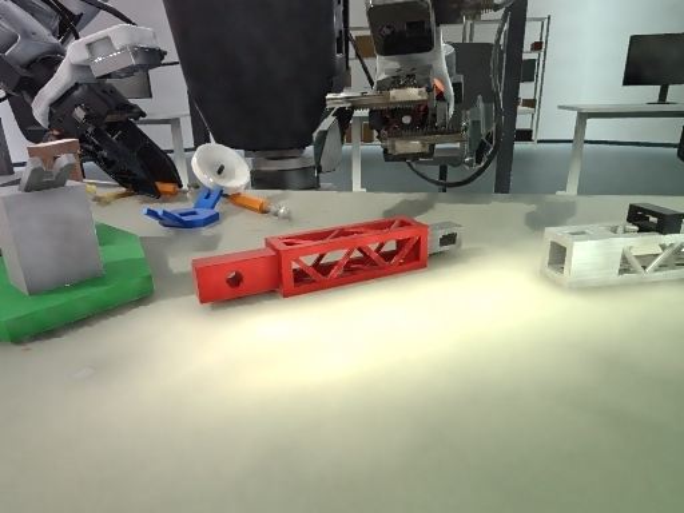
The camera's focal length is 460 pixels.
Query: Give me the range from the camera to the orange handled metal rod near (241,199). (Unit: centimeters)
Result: 36.0 cm
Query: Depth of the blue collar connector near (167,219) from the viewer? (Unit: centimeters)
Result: 30.0 cm
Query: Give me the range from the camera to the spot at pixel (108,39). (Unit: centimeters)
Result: 35.1 cm
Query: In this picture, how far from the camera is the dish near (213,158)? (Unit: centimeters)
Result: 37.6 cm
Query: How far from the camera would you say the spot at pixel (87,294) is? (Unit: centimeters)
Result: 18.6 cm
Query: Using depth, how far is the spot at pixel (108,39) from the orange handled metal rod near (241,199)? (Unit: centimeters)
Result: 15.6 cm
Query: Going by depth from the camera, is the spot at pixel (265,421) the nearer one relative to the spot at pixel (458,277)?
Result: Yes
